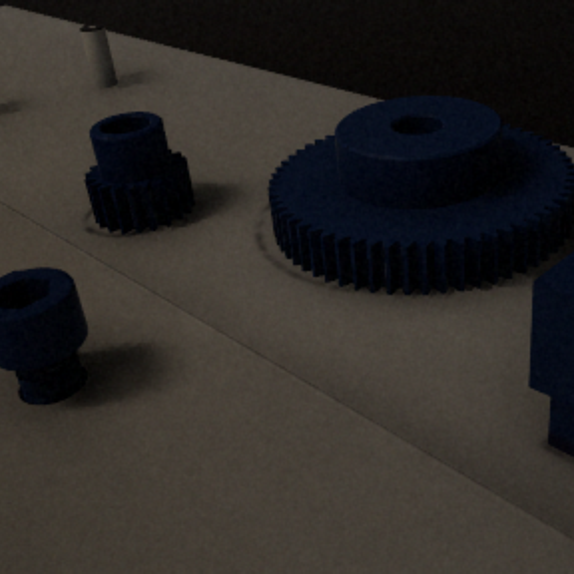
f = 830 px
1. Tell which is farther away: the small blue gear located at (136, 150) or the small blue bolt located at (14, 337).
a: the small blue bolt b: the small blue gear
b
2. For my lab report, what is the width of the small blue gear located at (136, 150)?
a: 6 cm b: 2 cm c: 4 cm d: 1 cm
b
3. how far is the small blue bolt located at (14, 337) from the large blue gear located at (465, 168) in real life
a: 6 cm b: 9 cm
b
